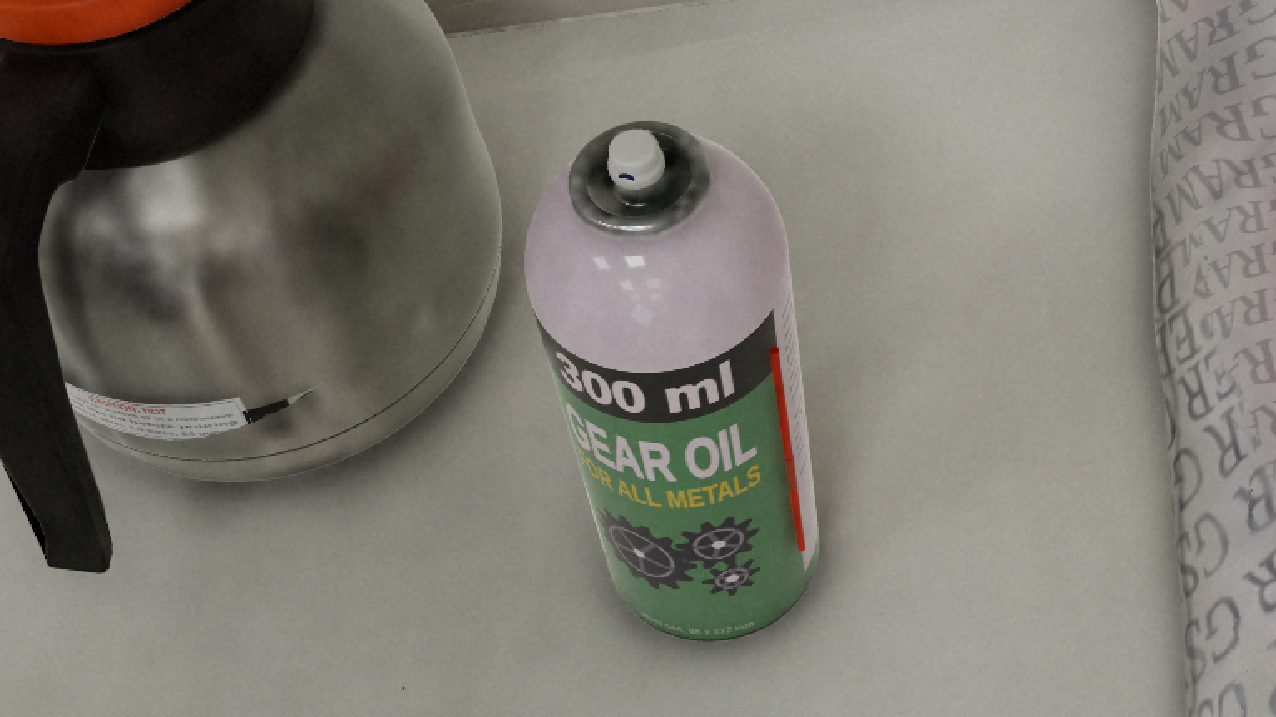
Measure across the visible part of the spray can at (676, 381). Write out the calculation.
Actual size ≈ 6.1 cm
Edge pixels: (557, 394), (799, 368)
Size in the image = √((799 − 557)² + (394 − 368)²) = 243 px
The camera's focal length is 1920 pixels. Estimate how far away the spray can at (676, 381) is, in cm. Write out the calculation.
Depth = focal length × actual size ÷ size in the image = 1920 × 6.1 ÷ 243 = 48.2 cm
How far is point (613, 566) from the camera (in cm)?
55.3
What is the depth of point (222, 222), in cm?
53.4
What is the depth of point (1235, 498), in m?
0.528
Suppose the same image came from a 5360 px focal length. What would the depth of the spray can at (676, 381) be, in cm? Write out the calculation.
Depth = focal length × actual size ÷ size in the image = 5360 × 6.1 ÷ 243 = 134.6 cm
